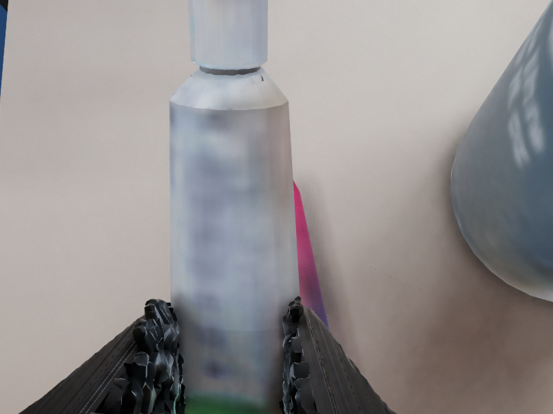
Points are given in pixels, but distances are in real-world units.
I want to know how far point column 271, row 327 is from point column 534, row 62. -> around 77 mm
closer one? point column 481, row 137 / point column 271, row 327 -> point column 271, row 327
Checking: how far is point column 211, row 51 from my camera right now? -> around 66 mm
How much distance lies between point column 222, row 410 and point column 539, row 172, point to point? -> around 80 mm
